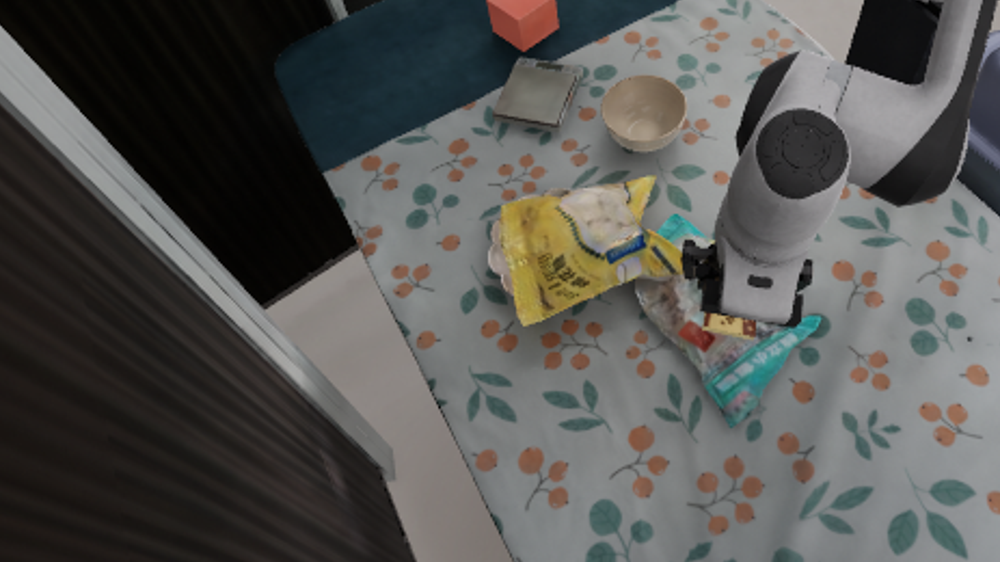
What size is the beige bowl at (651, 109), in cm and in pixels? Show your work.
True size ≈ 11.9 cm
Opposite edges: (600, 113), (686, 113)
Size in the image = 686 − 600 = 86 px
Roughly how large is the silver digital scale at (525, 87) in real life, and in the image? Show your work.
True size ≈ 10.5 cm
Opposite edges: (503, 87), (571, 100)
Size in the image = √((571 − 503)² + (100 − 87)²) = 69 px
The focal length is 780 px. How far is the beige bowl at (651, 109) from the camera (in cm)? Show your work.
Depth = focal length × true size ÷ size in the image = 780 × 11.9 ÷ 86 = 107.9 cm
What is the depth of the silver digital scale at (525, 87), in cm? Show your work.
Depth = focal length × true size ÷ size in the image = 780 × 10.5 ÷ 69 = 118.7 cm
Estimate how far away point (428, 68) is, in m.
1.21
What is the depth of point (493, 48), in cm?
122.3
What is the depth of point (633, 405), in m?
0.89
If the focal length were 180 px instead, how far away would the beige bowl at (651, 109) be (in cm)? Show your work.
Depth = focal length × true size ÷ size in the image = 180 × 11.9 ÷ 86 = 24.9 cm
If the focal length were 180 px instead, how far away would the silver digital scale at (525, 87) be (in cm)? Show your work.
Depth = focal length × true size ÷ size in the image = 180 × 10.5 ÷ 69 = 27.4 cm
